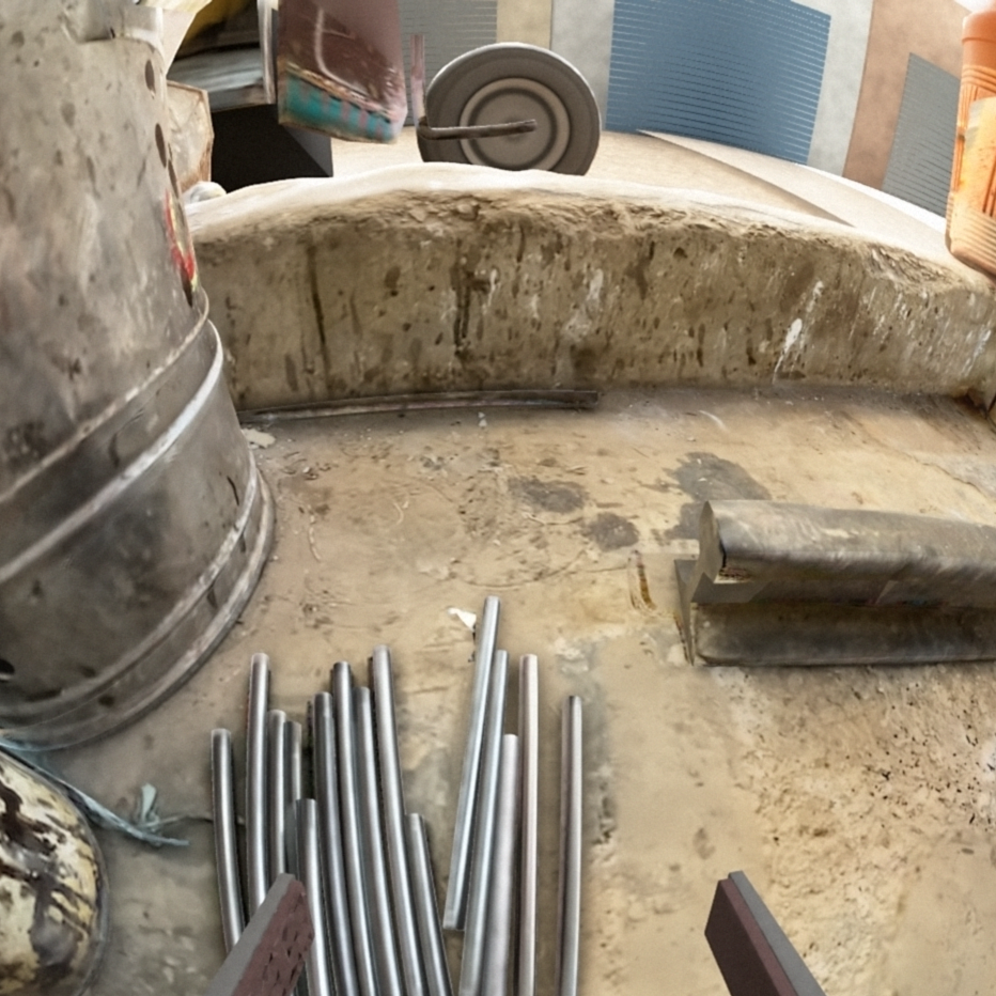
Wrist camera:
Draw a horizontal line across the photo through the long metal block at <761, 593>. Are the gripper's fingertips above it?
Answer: no
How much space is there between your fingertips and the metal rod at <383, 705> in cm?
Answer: 23.4
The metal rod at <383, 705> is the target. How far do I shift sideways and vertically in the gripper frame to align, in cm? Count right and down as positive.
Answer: (-7.8, 3.7)
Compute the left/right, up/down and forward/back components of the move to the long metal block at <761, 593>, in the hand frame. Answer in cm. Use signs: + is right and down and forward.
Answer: (19.0, -2.3, 27.0)
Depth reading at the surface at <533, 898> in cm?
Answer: 24.7
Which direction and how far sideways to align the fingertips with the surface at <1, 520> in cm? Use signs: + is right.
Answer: -25.1
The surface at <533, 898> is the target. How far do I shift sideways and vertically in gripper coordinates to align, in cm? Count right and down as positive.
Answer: (1.4, 11.8)
